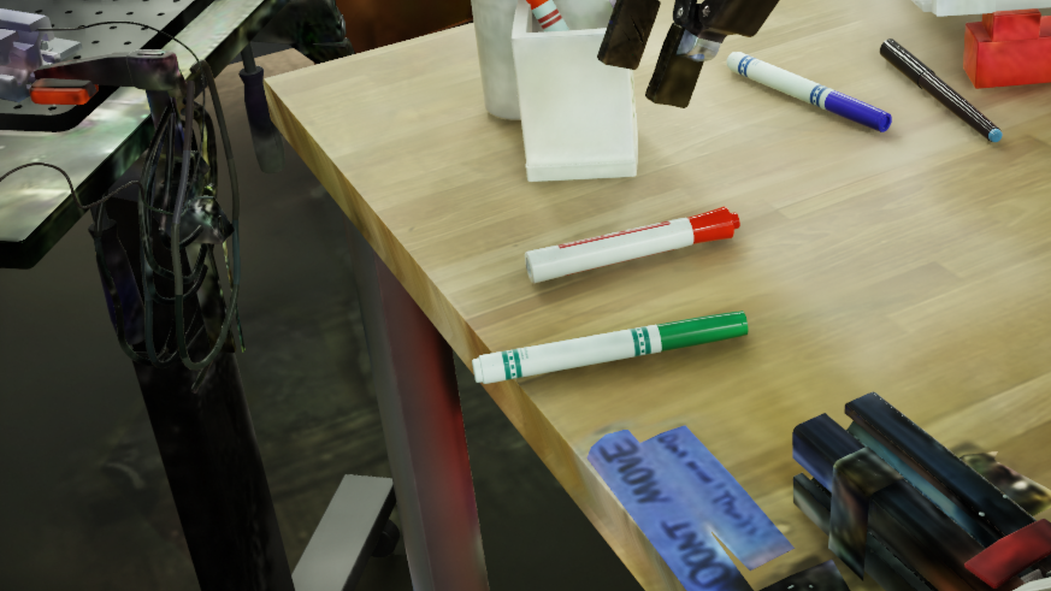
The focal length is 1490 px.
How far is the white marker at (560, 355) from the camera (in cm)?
73.7
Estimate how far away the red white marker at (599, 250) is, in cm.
82.8
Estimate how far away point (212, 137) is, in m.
1.017
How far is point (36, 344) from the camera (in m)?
2.153
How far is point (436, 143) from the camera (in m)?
0.958
